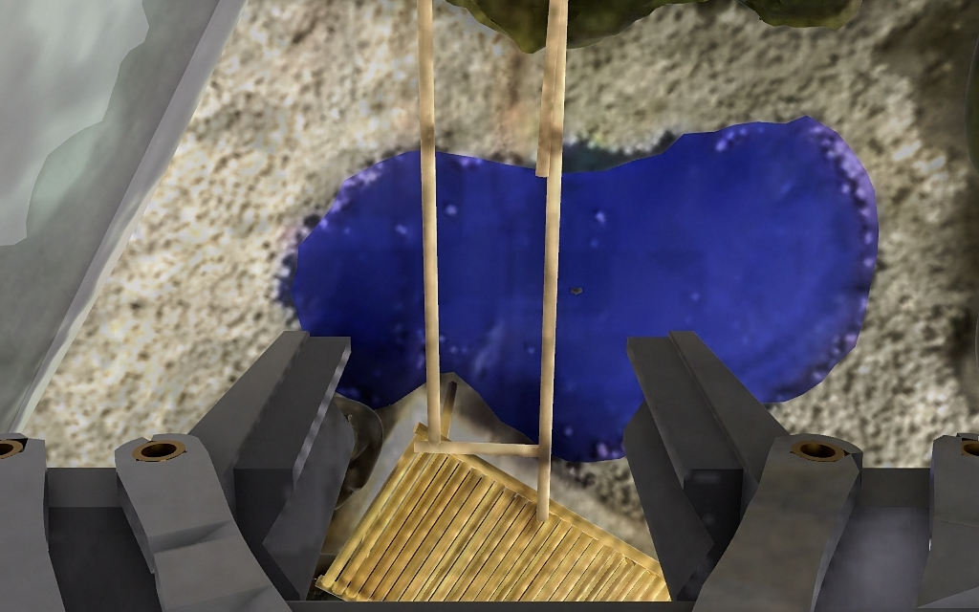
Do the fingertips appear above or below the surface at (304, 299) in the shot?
below
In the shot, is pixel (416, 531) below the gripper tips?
yes
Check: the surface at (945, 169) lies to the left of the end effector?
no
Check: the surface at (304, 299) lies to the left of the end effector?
yes
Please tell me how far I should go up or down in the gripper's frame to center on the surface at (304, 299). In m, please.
0.012 metres down
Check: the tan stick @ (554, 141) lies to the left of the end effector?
no
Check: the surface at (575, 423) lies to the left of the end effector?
no
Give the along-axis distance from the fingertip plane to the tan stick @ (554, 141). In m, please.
0.038 metres
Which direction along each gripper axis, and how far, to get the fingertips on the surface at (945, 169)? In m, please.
0.120 metres right, 0.027 metres up and 0.091 metres forward
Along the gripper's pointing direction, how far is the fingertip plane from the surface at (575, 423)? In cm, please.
10.3 centimetres
